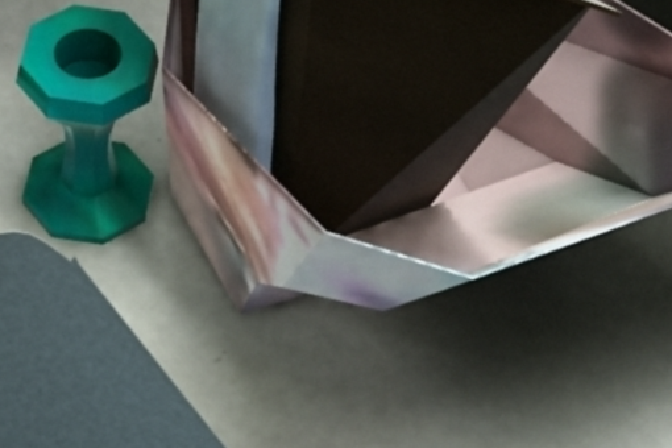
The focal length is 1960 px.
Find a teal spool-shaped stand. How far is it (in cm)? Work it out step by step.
Position in the image: (84, 190)
Opposite edges: (80, 240), (90, 6)
Apparent size = √((90 - 80)² + (240 - 6)²) = 234 px
Actual size ≈ 24.3 cm
Distance from the camera = focal length × actual size / apparent size = 1960 × 24.3 / 234 = 203.5 cm
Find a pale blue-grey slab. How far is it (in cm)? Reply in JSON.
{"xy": [229, 44], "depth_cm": 175.0}
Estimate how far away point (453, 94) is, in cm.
165.5
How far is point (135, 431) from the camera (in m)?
1.286
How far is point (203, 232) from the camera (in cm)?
194.1
